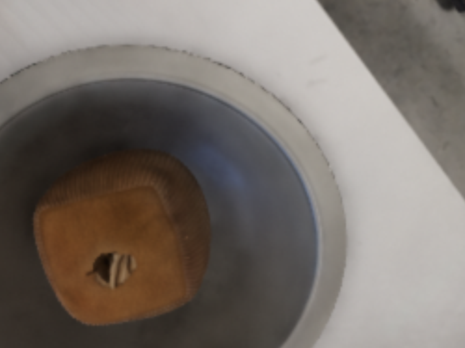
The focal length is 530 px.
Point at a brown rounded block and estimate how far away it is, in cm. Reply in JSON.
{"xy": [131, 233], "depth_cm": 20.9}
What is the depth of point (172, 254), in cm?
21.4
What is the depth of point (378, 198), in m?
0.201
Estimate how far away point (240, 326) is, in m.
0.247
